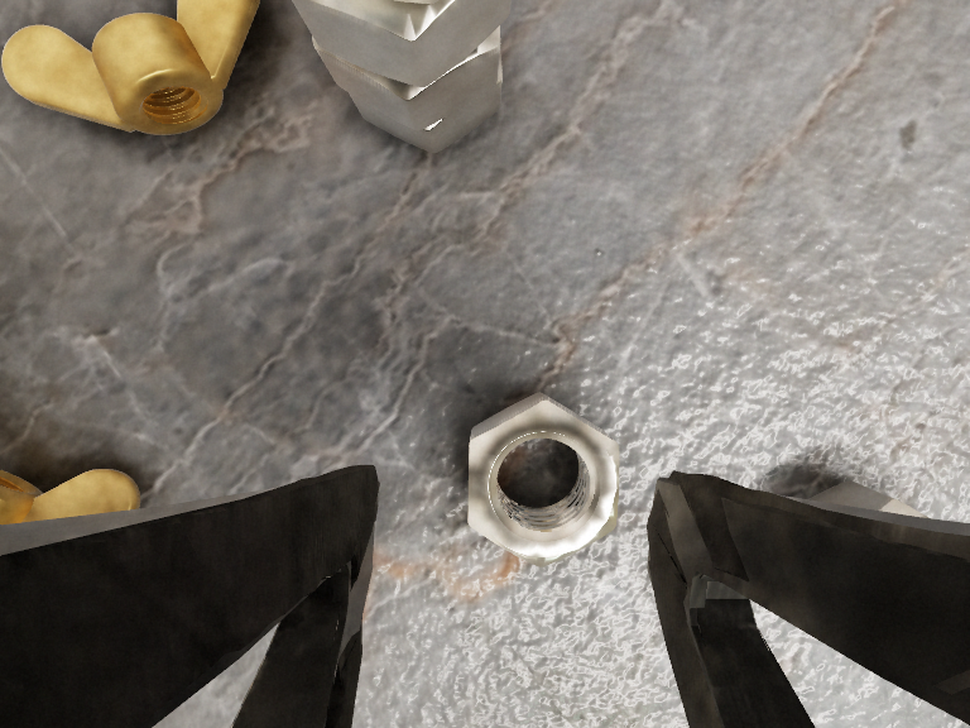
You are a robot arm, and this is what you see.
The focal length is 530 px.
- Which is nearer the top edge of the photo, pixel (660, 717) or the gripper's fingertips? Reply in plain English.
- The gripper's fingertips are nearer the top of the photo than pixel (660, 717).
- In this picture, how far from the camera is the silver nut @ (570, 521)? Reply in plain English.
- The camera is separated from the silver nut @ (570, 521) by 85 millimetres.
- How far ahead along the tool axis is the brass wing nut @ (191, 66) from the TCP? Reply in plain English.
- The forward distance from the fingertips along the gripper's pointing direction to the brass wing nut @ (191, 66) is 22 millimetres.
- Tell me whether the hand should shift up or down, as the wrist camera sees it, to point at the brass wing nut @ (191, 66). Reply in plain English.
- For the fingers to point right at the brass wing nut @ (191, 66), the wrist-cam view says move up.
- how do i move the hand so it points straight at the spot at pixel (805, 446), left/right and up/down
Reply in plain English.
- The in-plane displacement between the gripper axis and the spot at pixel (805, 446) amounts to 53 millimetres right and 2 millimetres up.
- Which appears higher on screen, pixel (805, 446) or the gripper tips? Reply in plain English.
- Pixel (805, 446) is higher in the image.
